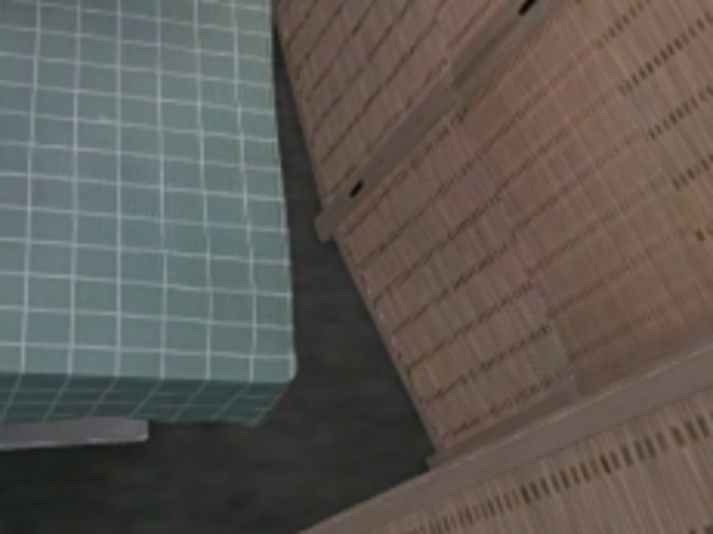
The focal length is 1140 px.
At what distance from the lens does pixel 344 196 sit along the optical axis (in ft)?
6.78

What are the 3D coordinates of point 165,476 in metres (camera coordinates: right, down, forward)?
(-0.316, 0.344, 1.897)

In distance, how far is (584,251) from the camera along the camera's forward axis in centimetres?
156.4

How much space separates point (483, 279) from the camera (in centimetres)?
178.1

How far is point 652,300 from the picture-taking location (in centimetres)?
148.2

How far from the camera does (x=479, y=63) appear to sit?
1.64m

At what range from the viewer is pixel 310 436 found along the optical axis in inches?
79.43

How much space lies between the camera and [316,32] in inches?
83.63

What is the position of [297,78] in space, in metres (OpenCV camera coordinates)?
(-0.115, -0.371, 2.217)

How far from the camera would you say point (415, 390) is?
2.04 meters

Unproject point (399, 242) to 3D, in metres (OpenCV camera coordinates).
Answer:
(0.074, -0.044, 1.953)

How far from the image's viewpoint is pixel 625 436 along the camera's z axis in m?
0.84
